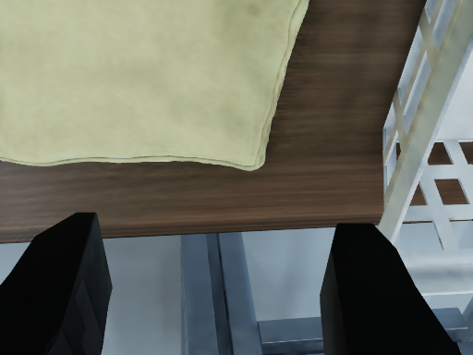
<question>left or right of the gripper, the spot at (468, 208)?</question>
<answer>right</answer>
<question>Is the spot at (323, 81) on the left or right of the gripper as seen in the photo?</question>
<answer>right</answer>
<question>my fingertips and the spot at (262, 150), less than 6.2 cm apart? Return a boolean.</question>
<answer>false</answer>
